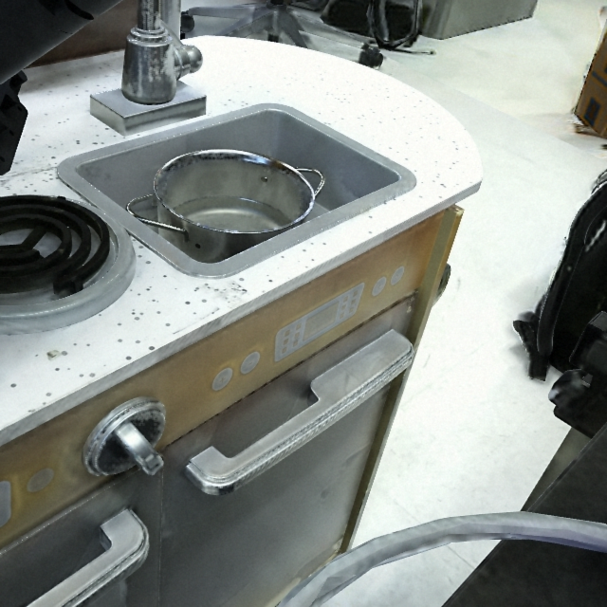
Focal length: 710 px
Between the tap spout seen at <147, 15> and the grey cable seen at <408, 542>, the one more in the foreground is the grey cable.
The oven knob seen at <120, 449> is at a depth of 41 centimeters.
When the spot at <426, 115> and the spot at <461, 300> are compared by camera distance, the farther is the spot at <461, 300>.
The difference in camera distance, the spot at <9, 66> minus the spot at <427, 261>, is -39 centimeters.
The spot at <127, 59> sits 59 centimeters from the camera.
